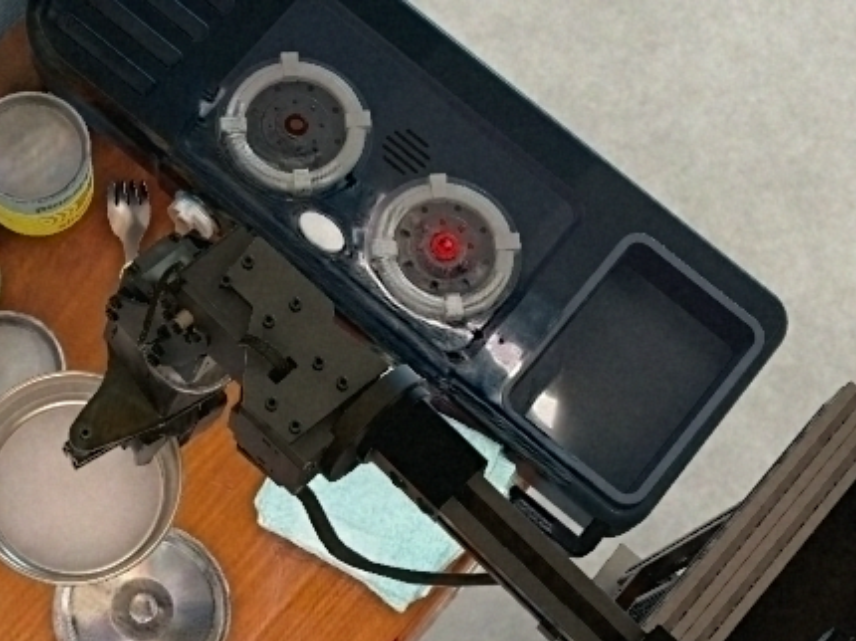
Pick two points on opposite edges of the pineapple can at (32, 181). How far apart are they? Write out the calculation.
Real size ≈ 8.2 cm
Edges: (24, 92), (38, 234)
Size in the image = √((38 - 24)² + (234 - 92)²) = 143 px
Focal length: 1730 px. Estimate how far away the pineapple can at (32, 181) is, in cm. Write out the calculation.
Depth = focal length · real size / size in the image = 1730 · 8.2 / 143 = 99.2 cm
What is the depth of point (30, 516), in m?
0.784
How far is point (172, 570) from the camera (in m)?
0.976
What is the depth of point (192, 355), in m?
0.639
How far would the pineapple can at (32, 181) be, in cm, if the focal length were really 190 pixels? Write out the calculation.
Depth = focal length · real size / size in the image = 190 · 8.2 / 143 = 10.9 cm
